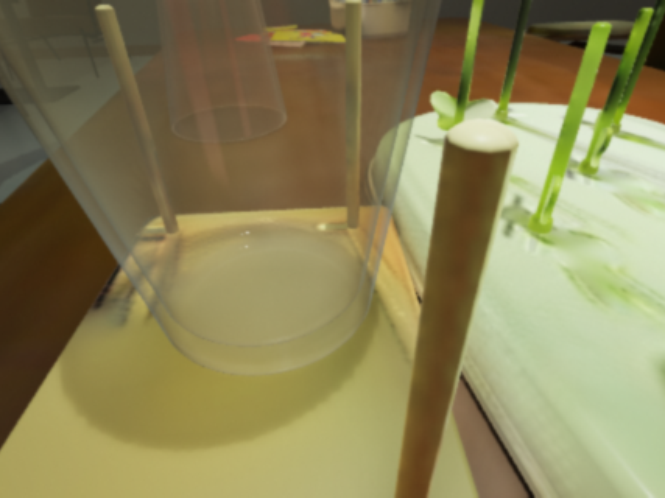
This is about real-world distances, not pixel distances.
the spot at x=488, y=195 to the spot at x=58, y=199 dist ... 10.6 inches.
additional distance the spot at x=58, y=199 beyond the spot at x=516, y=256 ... 3.7 inches.
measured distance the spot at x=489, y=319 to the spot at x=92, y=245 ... 7.2 inches.
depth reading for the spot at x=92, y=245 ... 7.8 inches.
